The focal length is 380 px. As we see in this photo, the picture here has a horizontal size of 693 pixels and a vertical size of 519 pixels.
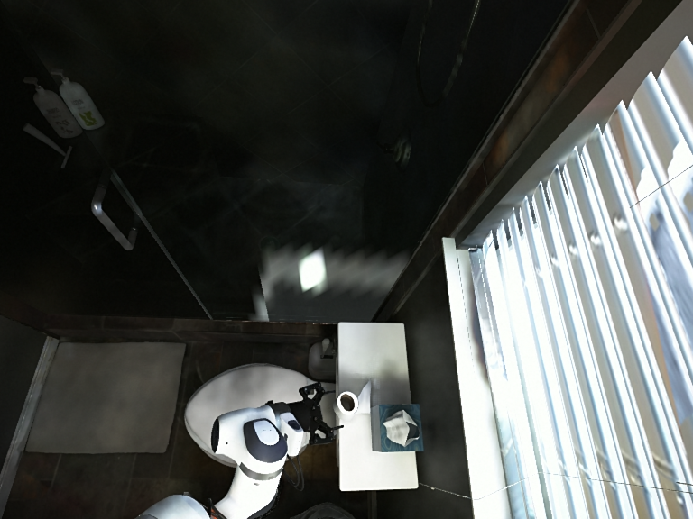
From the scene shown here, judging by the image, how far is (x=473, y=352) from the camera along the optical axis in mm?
808

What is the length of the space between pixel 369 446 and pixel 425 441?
6.14 inches

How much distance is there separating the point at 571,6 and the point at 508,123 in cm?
20.2

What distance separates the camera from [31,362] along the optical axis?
1.646 m

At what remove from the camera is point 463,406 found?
757 mm

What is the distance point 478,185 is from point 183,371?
1635 mm

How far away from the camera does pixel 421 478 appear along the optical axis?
42.24 inches

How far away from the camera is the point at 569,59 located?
527 mm

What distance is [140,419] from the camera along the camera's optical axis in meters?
1.703

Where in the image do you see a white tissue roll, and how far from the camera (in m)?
[352, 400], 1.028 m

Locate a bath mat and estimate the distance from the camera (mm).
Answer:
(136, 409), 1718 mm

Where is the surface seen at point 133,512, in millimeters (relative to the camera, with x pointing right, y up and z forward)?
(-884, -1051, 1568)

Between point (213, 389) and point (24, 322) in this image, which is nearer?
point (213, 389)

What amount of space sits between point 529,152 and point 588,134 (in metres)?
0.091

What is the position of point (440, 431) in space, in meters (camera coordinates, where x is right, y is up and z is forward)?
(0.235, -0.430, 0.952)

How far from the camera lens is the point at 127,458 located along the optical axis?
64.80 inches

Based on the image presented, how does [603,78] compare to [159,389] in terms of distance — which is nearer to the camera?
[603,78]

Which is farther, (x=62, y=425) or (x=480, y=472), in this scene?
(x=62, y=425)

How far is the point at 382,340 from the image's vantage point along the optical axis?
1.203 m

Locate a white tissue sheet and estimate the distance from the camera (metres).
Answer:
(401,429), 0.916 metres
